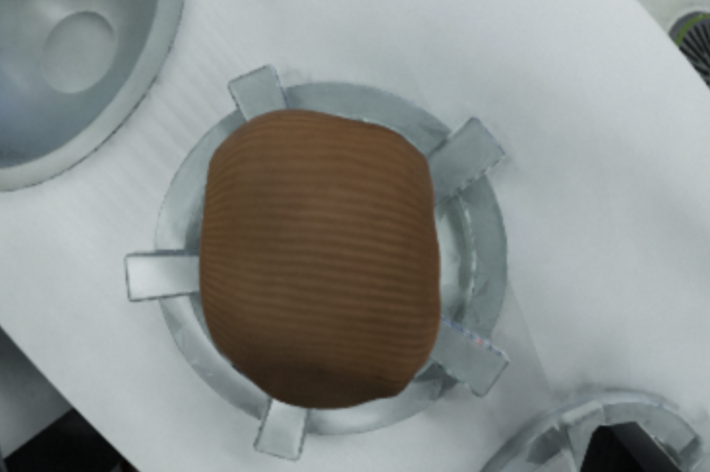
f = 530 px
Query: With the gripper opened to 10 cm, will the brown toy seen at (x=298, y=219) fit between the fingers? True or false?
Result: True.
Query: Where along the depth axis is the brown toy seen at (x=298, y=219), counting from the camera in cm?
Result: Approximately 10.5 cm.
